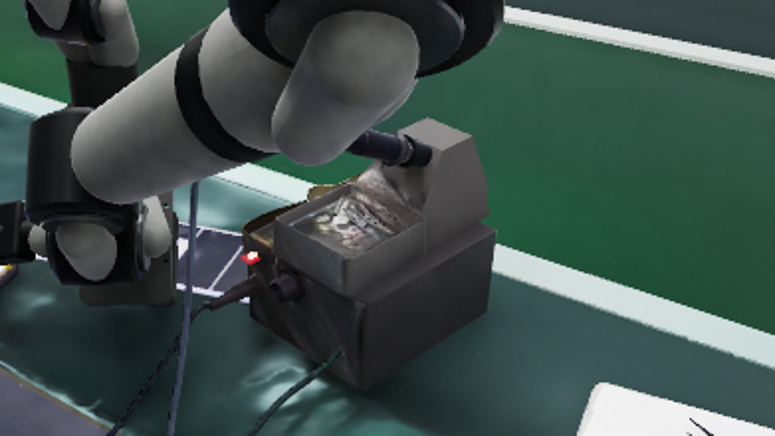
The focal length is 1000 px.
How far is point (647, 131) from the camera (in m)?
1.018
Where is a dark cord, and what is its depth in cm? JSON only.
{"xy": [169, 431], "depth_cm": 62.1}
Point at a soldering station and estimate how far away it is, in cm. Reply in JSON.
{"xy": [318, 312], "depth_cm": 68.3}
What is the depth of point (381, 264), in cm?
66.0
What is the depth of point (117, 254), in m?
0.591
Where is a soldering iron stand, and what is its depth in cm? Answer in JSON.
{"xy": [330, 236], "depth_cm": 67.5}
